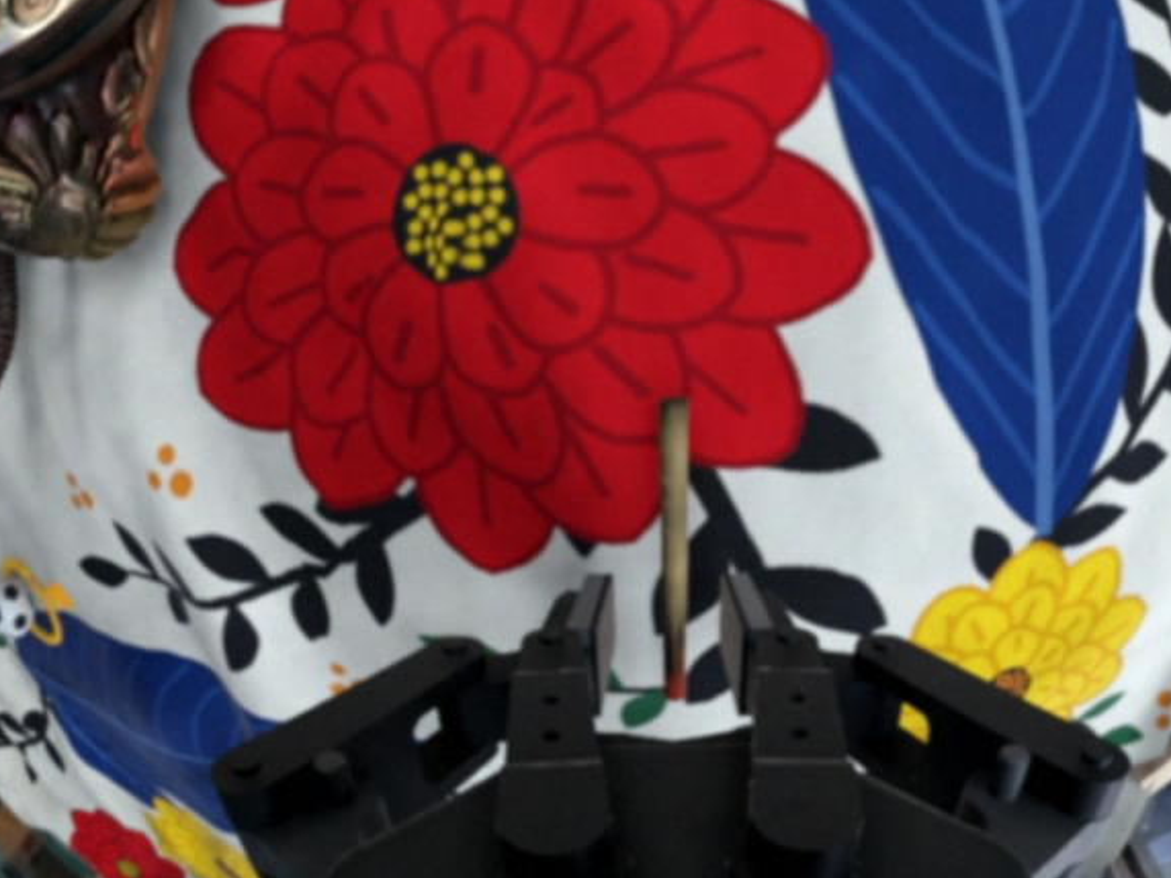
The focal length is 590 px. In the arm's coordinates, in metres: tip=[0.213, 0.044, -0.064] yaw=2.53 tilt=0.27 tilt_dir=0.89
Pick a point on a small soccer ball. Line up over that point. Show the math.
Small soccer ball: at (21, 612)
Spot straight below the gripper: (668, 576)
Error right in the image ≈ -0.369 m
Error up in the image ≈ -0.059 m
Image right, in the arm's axes = (cos(yaw), sin(yaw)) = (cos(2.53), sin(2.53)) = (-0.819, 0.574)
Image up, in the arm's axes = (-sin(yaw), cos(yaw)) = (-0.574, -0.819)
Move = error right × image right + error up × image up = -0.369 × (-0.819, 0.574) + (-0.059) × (-0.574, -0.819) = (0.336, -0.163) m
Goal = tip + move = (0.213, 0.044) + (0.336, -0.163) = (0.549, -0.119) m
Distance to move = √(0.336² + (-0.163)²) = 0.373 m
Lined up already (within 0.02 m)? 0.373 ≥ 0.02, so no
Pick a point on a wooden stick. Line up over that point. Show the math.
Wooden stick: at (672, 657)
Spot straight below the gripper: (668, 576)
Error right in the image ≈ 0.002 m
Error up in the image ≈ -0.032 m
Image right, in the arm's axes = (cos(yaw), sin(yaw)) = (cos(2.53), sin(2.53)) = (-0.819, 0.574)
Image up, in the arm's axes = (-sin(yaw), cos(yaw)) = (-0.574, -0.819)
Move = error right × image right + error up × image up = 0.002 × (-0.819, 0.574) + (-0.032) × (-0.574, -0.819) = (0.017, 0.027) m
Goal = tip + move = (0.213, 0.044) + (0.017, 0.027) = (0.230, 0.071) m
Distance to move = √(0.017² + 0.027²) = 0.032 m
Lined up already (within 0.02 m)? 0.032 ≥ 0.02, so no
